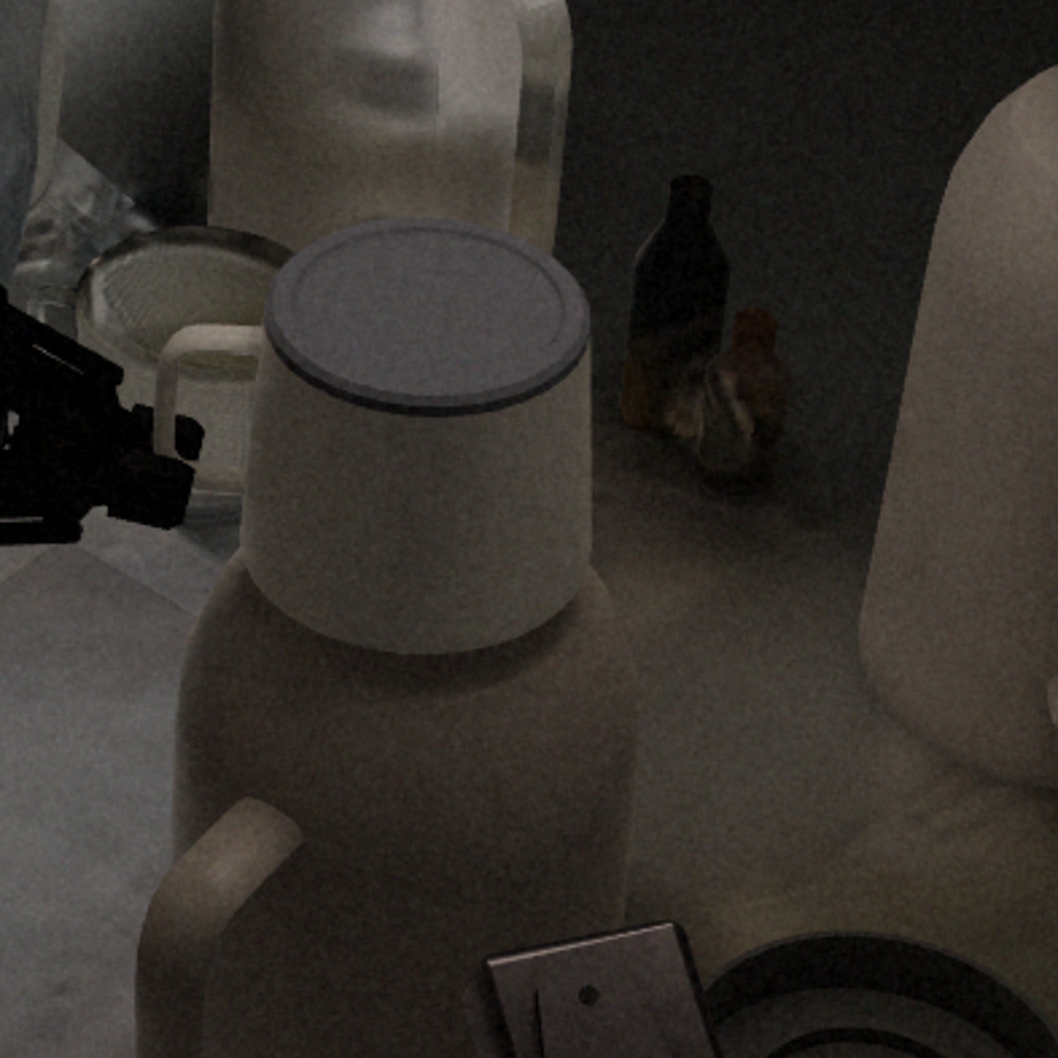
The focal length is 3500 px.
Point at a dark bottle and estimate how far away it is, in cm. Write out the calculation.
Position in the image: (695, 327)
Edge pixels: (630, 302), (723, 311)
Size in pixels = sqrt((723 - 630)^2 + (311 - 302)^2) = 93 px
Real size ≈ 3.5 cm
Depth = focal length * real size / size in pixels = 3500 * 3.5 / 93 = 131.7 cm
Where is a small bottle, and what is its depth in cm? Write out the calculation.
Position in the image: (760, 397)
Edge pixels: (702, 396), (788, 408)
Size in pixels = sqrt((788 - 702)^2 + (408 - 396)^2) = 87 px
Real size ≈ 3.2 cm
Depth = focal length * real size / size in pixels = 3500 * 3.2 / 87 = 128.7 cm
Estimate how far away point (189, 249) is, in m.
1.32
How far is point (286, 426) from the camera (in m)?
0.86
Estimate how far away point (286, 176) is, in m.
1.32
